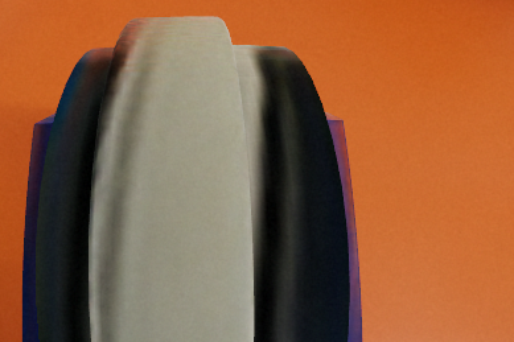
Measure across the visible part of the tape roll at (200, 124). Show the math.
Real size ≈ 2.7 cm
Opposite edges: (35, 256), (348, 256)
Size in pixels = 348 − 35 = 313 px
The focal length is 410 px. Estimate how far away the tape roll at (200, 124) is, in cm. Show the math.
Depth = focal length × real size / size in pixels = 410 × 2.7 / 313 = 3.5 cm
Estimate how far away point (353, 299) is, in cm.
6.4
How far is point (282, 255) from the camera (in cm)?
3.4
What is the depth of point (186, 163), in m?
0.032
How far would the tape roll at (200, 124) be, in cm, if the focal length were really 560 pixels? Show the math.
Depth = focal length × real size / size in pixels = 560 × 2.7 / 313 = 4.8 cm
